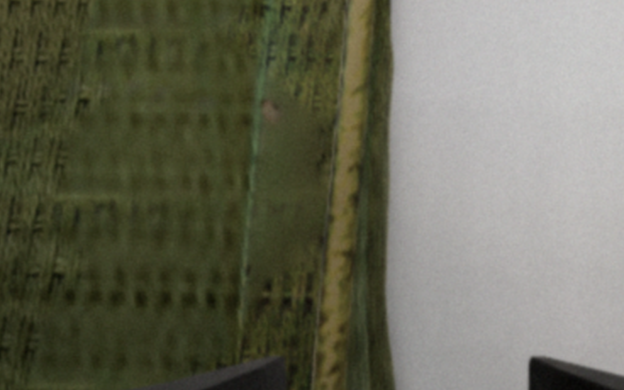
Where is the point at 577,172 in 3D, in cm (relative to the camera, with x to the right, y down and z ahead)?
(11.5, -0.9, 24.8)

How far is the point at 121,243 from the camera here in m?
0.274

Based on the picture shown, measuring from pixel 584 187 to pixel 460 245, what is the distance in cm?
5.9

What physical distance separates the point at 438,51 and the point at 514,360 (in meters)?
0.135

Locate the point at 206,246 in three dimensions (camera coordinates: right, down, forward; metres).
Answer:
(-0.042, 0.020, 0.268)

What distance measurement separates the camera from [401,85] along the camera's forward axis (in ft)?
0.873

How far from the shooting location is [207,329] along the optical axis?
264 mm

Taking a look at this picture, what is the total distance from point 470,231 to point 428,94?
63mm

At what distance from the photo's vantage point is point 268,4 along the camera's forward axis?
0.277 meters

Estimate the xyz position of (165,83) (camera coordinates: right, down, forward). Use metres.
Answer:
(-0.064, -0.051, 0.280)

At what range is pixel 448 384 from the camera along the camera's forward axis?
249 mm

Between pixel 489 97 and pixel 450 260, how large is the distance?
0.073 metres

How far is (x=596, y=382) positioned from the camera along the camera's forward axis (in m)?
0.068

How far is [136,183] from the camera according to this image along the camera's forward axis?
0.276 metres

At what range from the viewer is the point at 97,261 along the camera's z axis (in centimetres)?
27.5

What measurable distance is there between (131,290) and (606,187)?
20.4 cm

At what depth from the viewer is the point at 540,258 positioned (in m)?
0.248
